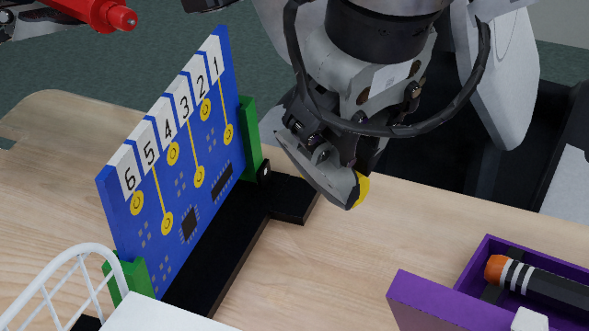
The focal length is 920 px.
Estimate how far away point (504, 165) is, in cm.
143.9
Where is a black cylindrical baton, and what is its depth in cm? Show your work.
Location: (571, 298)
Edge pixels: (534, 299), (545, 270)
Apparent span = √((545 − 534)² + (299 − 270)²) = 31 px
Actual span ≈ 2.2 cm
Distance from the camera = focal length × actual span ÷ apparent span = 920 × 2.2 ÷ 31 = 65.3 cm
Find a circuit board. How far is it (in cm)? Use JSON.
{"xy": [142, 186], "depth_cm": 61.6}
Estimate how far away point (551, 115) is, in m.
1.49
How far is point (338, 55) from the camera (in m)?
0.48
